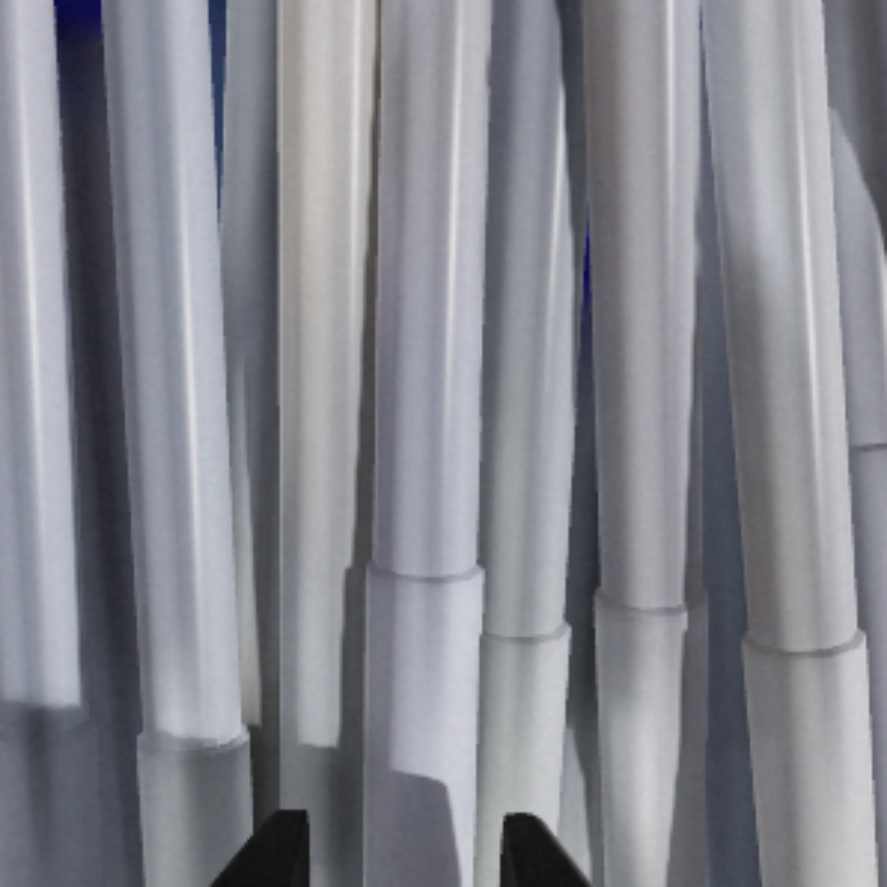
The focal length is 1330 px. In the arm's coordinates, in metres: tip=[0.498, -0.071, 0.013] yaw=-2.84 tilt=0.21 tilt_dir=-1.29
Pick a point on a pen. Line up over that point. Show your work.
Pen: at (406, 730)
Spot straight below the gripper: (405, 846)
Gap right in the image ≈ 0.000 m
Gap up in the image ≈ 0.011 m
Image right, in the arm's axes = (cos(yaw), sin(yaw)) = (cos(-2.84), sin(-2.84)) = (-0.955, -0.297)
Image up, in the arm's axes = (-sin(yaw), cos(yaw)) = (0.297, -0.955)
Move = gap right * image right + gap up * image up = 0.000 * (-0.955, -0.297) + 0.011 * (0.297, -0.955) = (0.003, -0.011) m
Goal = tip + move = (0.498, -0.071) + (0.003, -0.011) = (0.501, -0.082) m
Distance to move = sqrt(0.003^2 + (-0.011)^2) = 0.011 m
Lined up before the move (within 0.02 m)? 0.011 < 0.02, so yes
